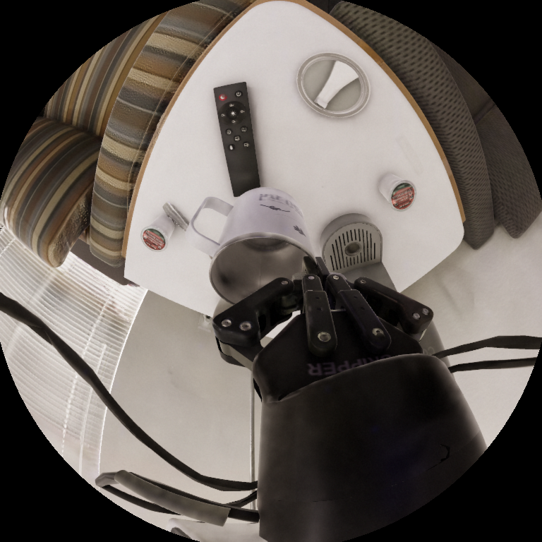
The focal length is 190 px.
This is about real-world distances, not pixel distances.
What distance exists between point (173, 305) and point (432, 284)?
1.070 m

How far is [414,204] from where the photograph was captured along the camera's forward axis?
0.255m

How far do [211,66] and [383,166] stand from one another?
0.874 feet

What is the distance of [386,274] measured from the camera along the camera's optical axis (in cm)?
28.9

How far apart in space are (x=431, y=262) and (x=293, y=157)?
0.399 m

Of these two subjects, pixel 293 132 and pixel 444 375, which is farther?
pixel 293 132

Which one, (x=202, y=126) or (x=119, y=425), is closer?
(x=202, y=126)

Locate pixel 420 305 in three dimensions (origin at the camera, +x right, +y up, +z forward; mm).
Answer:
(90, -21, 91)

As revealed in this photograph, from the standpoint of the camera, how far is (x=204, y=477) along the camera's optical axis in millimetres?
42

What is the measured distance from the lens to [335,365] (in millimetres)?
67

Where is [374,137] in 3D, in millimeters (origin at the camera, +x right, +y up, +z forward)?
(139, 180, 189)

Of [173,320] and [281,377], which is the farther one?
[173,320]

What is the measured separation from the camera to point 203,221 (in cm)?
28.7

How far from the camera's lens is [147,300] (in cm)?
74.4

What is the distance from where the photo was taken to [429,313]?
0.276ft

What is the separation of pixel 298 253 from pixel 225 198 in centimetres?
13.9

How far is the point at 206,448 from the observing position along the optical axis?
500 millimetres
